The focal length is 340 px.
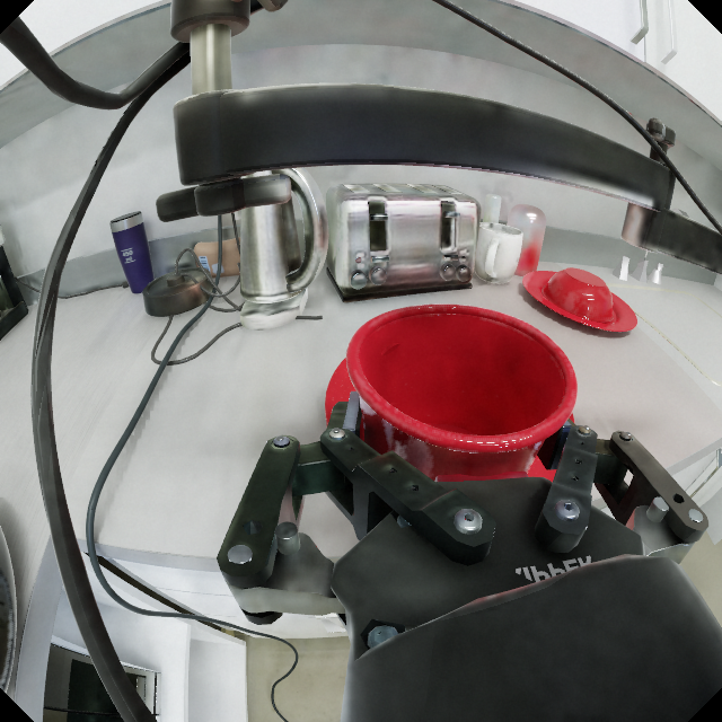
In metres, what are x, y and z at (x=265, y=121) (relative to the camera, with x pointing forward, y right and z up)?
(0.073, -0.026, 0.066)

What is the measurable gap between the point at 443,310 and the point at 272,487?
0.114 m

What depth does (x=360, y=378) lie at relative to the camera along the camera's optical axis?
0.112m

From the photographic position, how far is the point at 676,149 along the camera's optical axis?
58.1 cm

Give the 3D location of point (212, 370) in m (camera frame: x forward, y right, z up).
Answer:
(0.416, -0.197, -0.013)

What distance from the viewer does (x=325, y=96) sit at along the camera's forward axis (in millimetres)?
72

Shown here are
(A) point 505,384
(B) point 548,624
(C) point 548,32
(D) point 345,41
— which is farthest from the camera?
(D) point 345,41

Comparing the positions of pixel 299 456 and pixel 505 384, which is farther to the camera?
pixel 505 384

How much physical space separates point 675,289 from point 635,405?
834 mm

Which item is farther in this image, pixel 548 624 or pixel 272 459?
pixel 272 459

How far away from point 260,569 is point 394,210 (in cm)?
51.9

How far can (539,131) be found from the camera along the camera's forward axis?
0.086 meters

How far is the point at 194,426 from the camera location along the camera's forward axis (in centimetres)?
33.6

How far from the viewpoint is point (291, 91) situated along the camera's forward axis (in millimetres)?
69

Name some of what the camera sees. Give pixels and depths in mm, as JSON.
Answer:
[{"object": "plate", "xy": [622, 322], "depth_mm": 503}, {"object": "toaster", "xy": [377, 232], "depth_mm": 503}]

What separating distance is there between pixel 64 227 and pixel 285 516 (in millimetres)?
104

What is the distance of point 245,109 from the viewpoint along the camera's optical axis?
0.229 ft

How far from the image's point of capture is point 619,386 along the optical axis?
1.256ft
